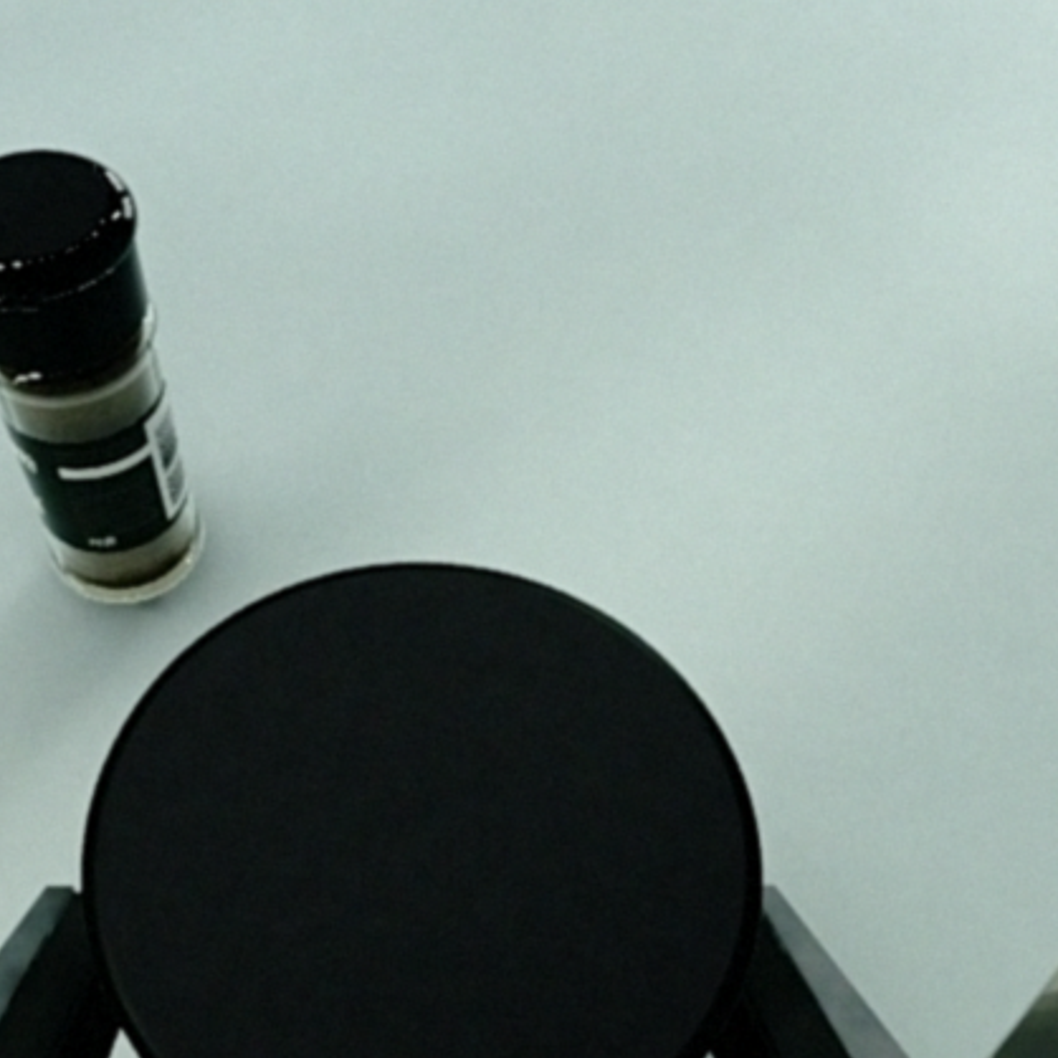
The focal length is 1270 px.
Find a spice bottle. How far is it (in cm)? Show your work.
Position in the image: (84, 474)
Endpoints: (23, 475), (179, 441)
Size in the image = √((179 − 23)² + (475 − 441)²) = 160 px
Physical size ≈ 3.6 cm
Depth = focal length × physical size ÷ size in the image = 1270 × 3.6 ÷ 160 = 28.6 cm
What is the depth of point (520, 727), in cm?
16.8
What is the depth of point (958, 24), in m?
0.465
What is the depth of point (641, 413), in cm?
36.1
